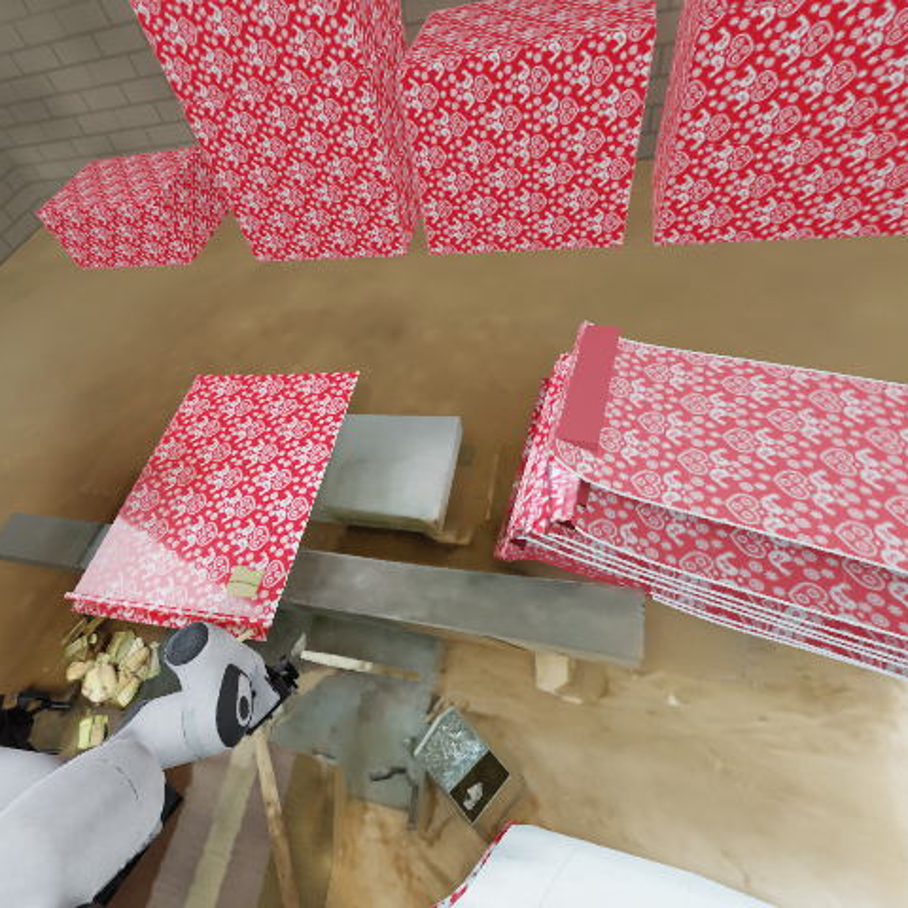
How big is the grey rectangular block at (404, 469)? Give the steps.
Real size ≈ 33.0 cm
Opposite edges: (327, 462), (453, 475)
Apparent size = √((453 − 327)² + (475 − 462)²) = 127 px
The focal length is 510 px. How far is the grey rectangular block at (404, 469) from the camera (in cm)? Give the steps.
Distance from the camera = focal length × real size ÷ apparent size = 510 × 33.0 ÷ 127 = 132.5 cm
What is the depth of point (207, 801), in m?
1.01
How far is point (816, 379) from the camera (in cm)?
104.7
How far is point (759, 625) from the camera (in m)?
0.93
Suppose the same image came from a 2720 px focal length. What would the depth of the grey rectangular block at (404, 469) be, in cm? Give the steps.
Distance from the camera = focal length × real size ÷ apparent size = 2720 × 33.0 ÷ 127 = 706.8 cm
